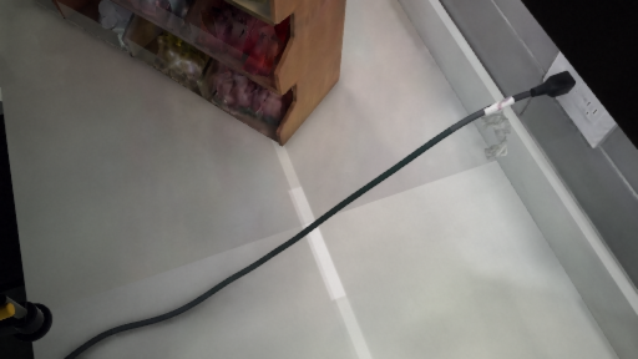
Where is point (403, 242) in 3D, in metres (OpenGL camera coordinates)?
(0.129, -0.097, -0.809)

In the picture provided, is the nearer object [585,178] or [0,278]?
[585,178]

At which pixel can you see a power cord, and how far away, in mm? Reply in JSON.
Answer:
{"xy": [460, 125], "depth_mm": 655}

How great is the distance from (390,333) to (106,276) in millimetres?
420

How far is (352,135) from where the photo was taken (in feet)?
2.960

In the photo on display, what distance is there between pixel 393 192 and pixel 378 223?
0.062 metres

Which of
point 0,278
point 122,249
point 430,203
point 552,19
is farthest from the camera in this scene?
point 0,278

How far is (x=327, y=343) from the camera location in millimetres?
733

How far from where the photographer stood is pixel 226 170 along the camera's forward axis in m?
0.862

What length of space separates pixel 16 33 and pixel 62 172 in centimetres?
33.8

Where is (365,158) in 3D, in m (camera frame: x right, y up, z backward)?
(0.078, 0.034, -0.880)

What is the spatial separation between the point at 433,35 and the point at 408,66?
2.77 inches

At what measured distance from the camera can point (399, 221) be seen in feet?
2.712

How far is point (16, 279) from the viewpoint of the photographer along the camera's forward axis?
5.206 ft

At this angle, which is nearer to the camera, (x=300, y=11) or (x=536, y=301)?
(x=300, y=11)

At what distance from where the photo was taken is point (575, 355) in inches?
28.93

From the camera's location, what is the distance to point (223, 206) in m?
0.830

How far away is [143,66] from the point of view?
96.1 cm
